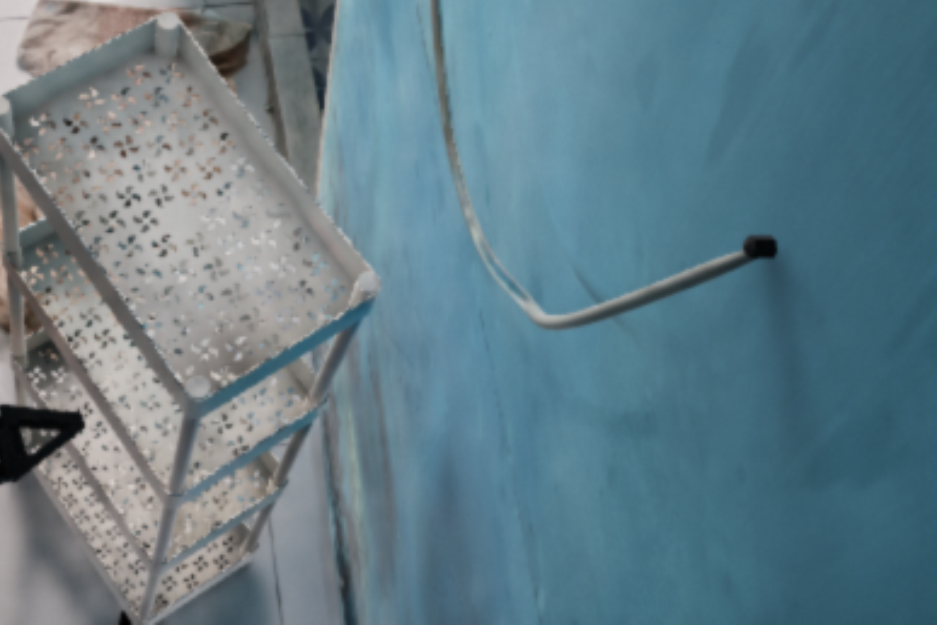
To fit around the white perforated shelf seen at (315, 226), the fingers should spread 19.5 cm.
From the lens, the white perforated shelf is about 115.7 cm away.
